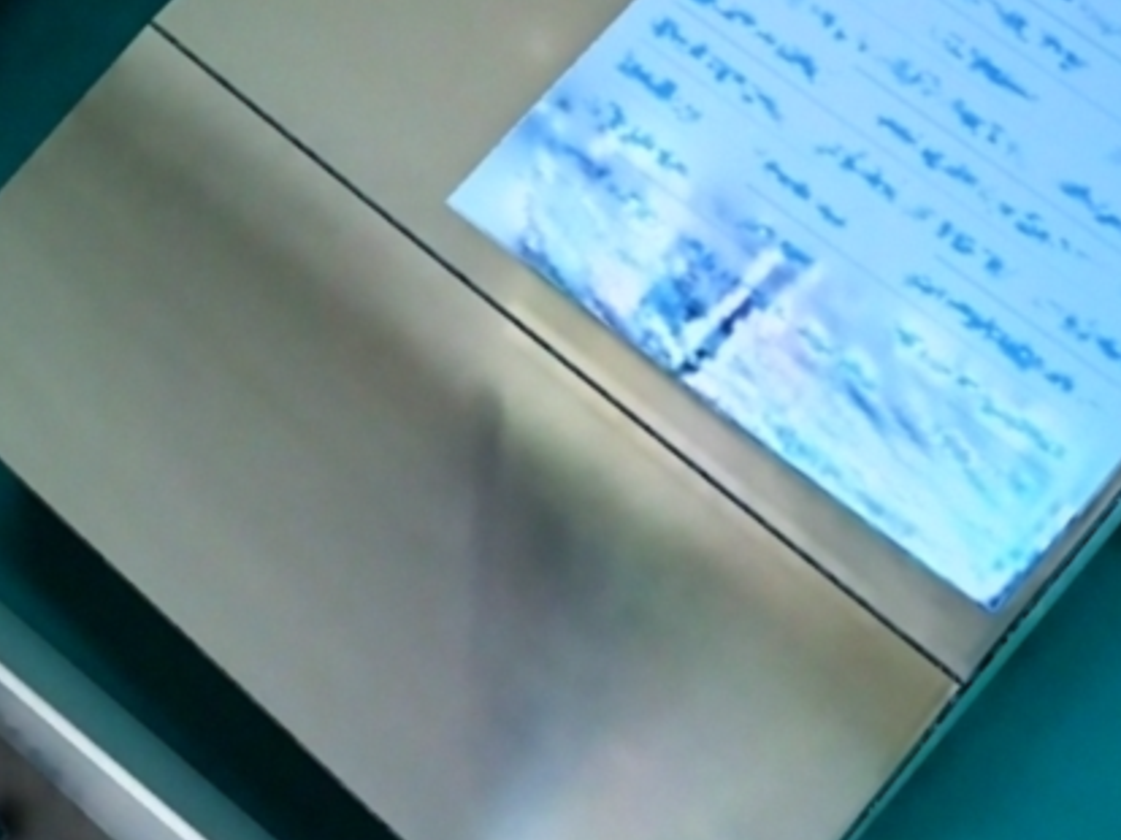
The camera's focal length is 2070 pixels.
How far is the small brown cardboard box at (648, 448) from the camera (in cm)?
65.1
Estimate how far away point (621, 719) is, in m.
0.592
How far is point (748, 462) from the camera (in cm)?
60.7
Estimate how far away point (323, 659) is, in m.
0.612
